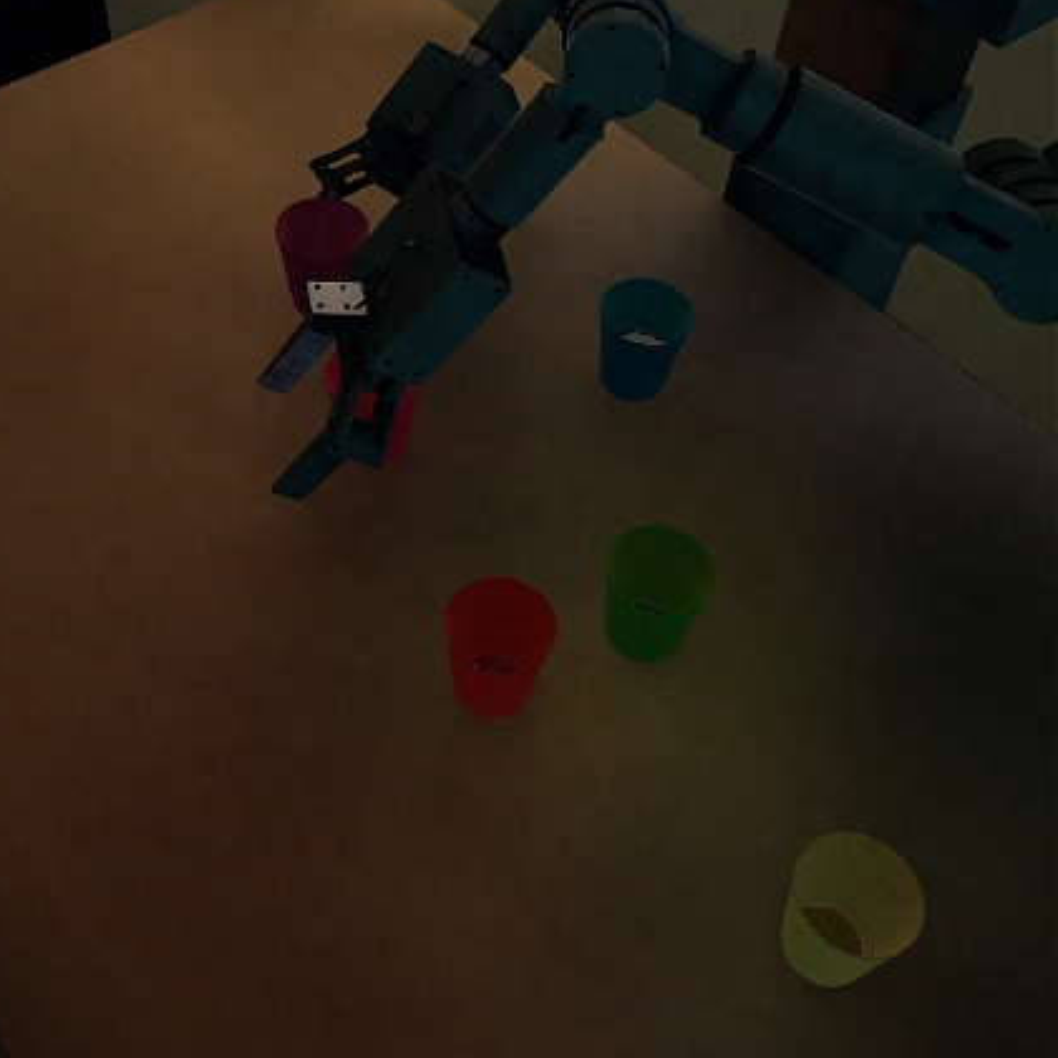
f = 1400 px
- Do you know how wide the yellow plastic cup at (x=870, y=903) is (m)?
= 0.094
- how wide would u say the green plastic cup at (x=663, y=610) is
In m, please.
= 0.075
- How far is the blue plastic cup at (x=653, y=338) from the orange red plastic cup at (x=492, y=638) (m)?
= 0.326
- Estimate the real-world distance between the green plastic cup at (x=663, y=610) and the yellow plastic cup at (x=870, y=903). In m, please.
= 0.253
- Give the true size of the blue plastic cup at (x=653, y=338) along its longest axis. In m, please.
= 0.103
